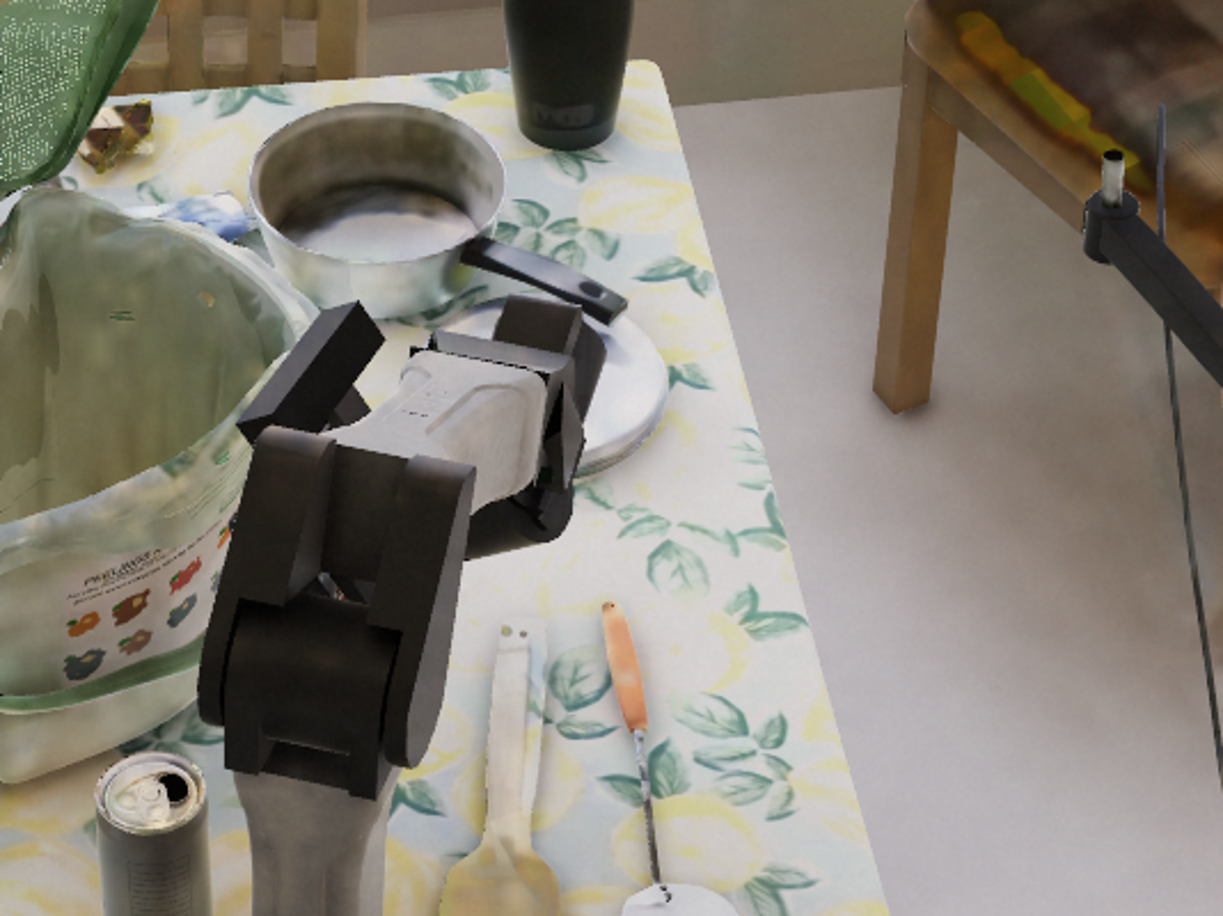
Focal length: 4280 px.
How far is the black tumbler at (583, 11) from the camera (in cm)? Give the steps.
Actual span ≈ 8.4 cm
Edges: (503, 11), (634, 11)
Span in pixels = 634 - 503 = 131 px
Distance = focal length × actual span / span in pixels = 4280 × 8.4 / 131 = 274.4 cm
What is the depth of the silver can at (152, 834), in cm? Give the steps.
Actual span ≈ 5.7 cm
Edges: (96, 837), (210, 831)
Span in pixels = √((210 - 96)² + (837 - 831)²) = 114 px
Distance = focal length × actual span / span in pixels = 4280 × 5.7 / 114 = 214.0 cm
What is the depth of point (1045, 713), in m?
3.501
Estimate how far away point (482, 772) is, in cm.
237.9
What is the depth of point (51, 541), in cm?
220.8
